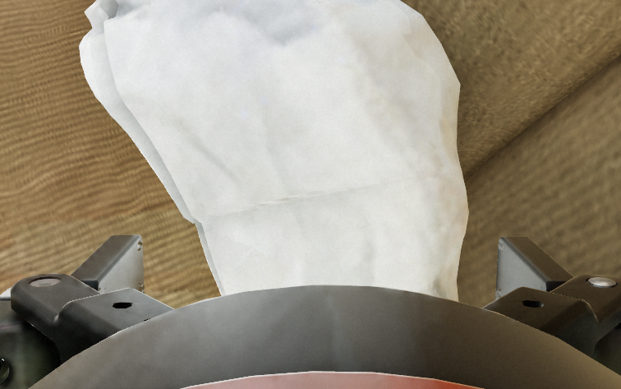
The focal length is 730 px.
(1) Find the distance between the spot at pixel (315, 213) and the camera. Answer in a sentence.
Solution: The spot at pixel (315, 213) appears at a camera distance of 16.9 cm.
(2) Is the separation between the spot at pixel (362, 206) and the camera under 8 cm? True or false?
Solution: false
(3) Which sits closer to the camera, the spot at pixel (340, 308) or the spot at pixel (479, 68), in this frame? Answer in a sentence.
Solution: Comparing how far the spot at pixel (340, 308) and the spot at pixel (479, 68) are from the camera, the nearer is the spot at pixel (340, 308).
